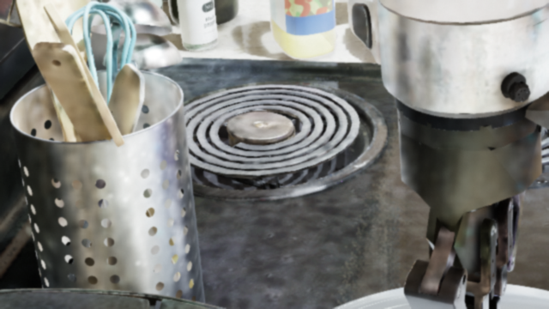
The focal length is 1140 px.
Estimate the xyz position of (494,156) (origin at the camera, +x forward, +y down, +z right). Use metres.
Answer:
(0.556, 0.001, 0.107)

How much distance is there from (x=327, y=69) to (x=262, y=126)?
0.507ft

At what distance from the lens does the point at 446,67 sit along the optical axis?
52.9 centimetres

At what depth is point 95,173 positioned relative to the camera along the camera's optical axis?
744mm

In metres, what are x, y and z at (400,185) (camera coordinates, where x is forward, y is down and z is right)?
(1.019, 0.028, 0.112)

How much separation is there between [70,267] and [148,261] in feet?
0.18

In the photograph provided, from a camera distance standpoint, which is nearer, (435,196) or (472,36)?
(472,36)

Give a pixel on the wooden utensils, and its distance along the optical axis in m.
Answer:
(69,87), 0.691 m

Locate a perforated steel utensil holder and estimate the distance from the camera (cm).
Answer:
[126, 215], 76.2 cm

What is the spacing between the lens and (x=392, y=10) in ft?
1.77

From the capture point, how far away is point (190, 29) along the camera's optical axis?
1.41 m

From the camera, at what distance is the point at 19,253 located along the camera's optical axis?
3.158 feet

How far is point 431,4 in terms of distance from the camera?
0.52m

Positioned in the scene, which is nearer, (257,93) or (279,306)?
(279,306)

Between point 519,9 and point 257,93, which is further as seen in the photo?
point 257,93

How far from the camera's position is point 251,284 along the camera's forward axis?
0.90 meters

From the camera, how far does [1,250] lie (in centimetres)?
95.4

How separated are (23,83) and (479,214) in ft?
1.85

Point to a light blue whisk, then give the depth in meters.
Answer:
(119,15), 0.796 meters

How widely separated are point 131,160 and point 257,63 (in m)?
0.52
